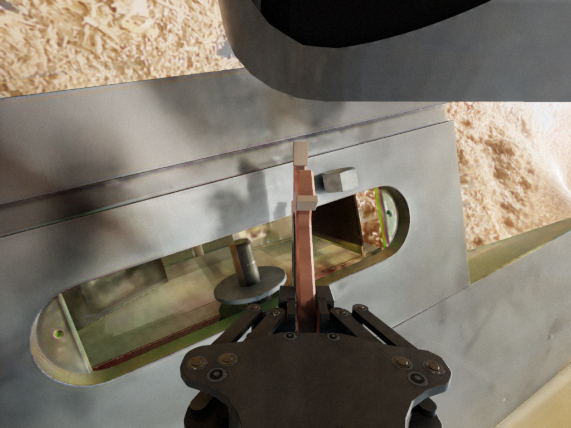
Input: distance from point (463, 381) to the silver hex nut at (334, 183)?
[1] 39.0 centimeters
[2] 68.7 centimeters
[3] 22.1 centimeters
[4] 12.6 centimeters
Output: 1
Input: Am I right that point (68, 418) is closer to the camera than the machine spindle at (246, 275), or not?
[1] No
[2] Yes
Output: 2
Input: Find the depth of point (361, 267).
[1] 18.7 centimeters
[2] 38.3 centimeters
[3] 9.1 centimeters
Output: 2
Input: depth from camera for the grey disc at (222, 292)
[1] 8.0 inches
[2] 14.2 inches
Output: 2
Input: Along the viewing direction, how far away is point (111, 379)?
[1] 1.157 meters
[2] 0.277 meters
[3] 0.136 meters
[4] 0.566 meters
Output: 2
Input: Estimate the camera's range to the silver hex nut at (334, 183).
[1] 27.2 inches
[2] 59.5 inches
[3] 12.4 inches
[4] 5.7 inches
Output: 3
